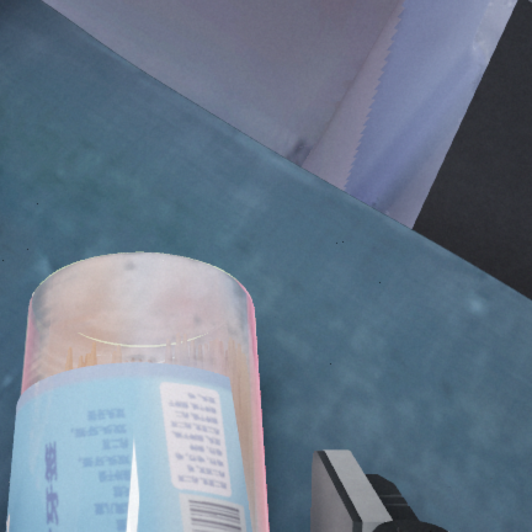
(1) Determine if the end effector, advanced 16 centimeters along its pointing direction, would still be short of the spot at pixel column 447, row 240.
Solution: Yes
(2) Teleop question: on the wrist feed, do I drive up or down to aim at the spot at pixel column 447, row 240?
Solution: up
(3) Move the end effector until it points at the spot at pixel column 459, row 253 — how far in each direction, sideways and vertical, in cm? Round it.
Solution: 14 right and 2 up
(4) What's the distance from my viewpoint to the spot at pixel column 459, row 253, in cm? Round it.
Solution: 41
